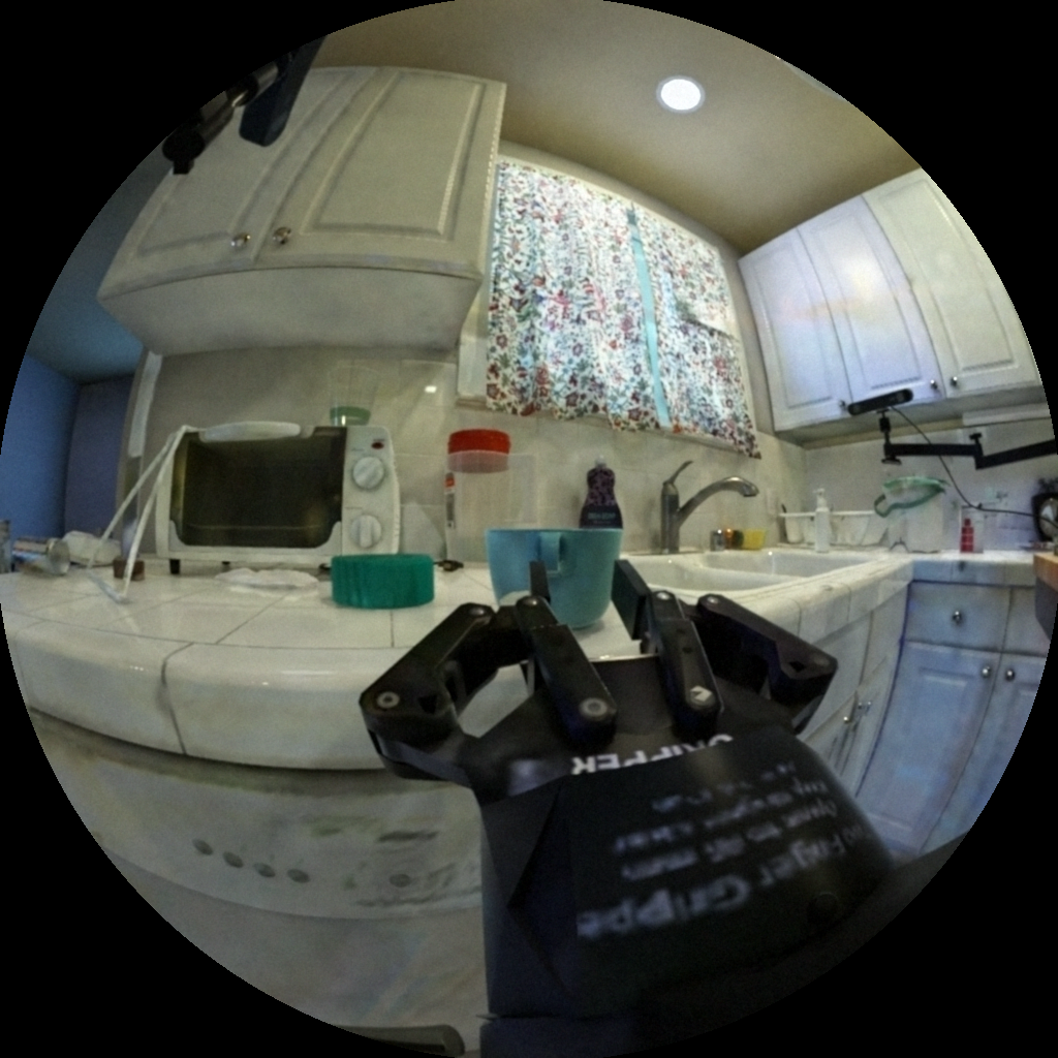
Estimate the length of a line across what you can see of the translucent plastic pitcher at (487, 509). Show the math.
Physical size ≈ 16.6 cm
Edge pixels: (445, 509), (537, 509)
Size in pixels = 537 - 445 = 92 px
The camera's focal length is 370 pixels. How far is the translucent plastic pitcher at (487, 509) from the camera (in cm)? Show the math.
Distance = focal length · physical size / size in pixels = 370 · 16.6 / 92 = 66.8 cm
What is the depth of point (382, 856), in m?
0.14
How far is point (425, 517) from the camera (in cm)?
76.1
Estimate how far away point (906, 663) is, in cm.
53.6
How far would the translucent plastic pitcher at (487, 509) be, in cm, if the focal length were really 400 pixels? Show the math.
Distance = focal length · physical size / size in pixels = 400 · 16.6 / 92 = 72.2 cm
